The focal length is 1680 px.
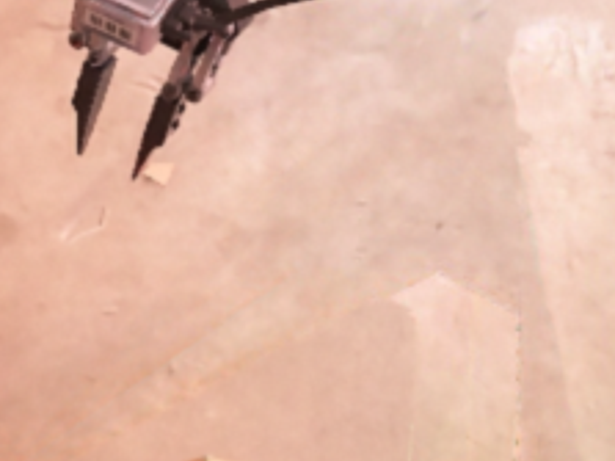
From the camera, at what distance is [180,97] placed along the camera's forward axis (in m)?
0.883

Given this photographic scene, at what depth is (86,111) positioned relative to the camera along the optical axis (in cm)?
89.8

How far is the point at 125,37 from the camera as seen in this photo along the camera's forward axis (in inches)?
31.38

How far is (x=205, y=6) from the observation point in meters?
0.846

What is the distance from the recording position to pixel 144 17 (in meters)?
0.785
